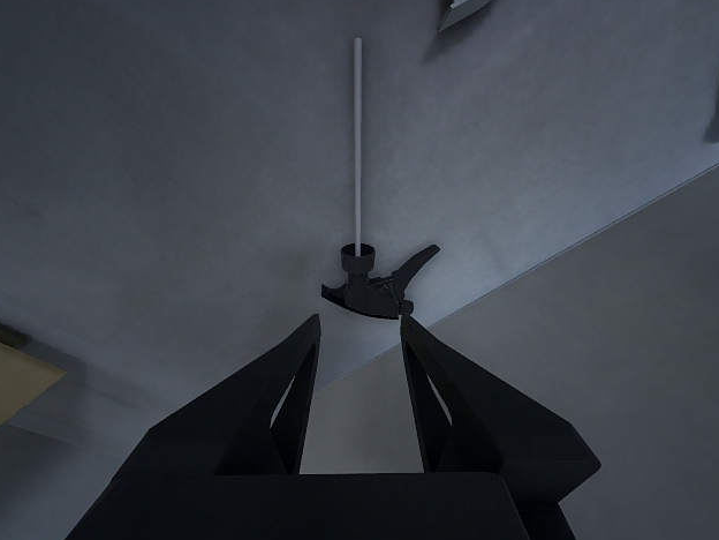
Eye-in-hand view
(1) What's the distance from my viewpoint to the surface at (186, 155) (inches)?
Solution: 6.1 inches
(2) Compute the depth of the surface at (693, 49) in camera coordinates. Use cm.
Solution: 12.6 centimetres
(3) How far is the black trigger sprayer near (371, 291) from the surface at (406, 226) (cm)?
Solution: 6.2 centimetres
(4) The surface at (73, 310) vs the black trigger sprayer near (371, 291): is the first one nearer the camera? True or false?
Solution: false
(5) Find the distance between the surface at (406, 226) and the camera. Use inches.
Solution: 7.1 inches
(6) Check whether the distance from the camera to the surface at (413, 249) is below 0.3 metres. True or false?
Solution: true
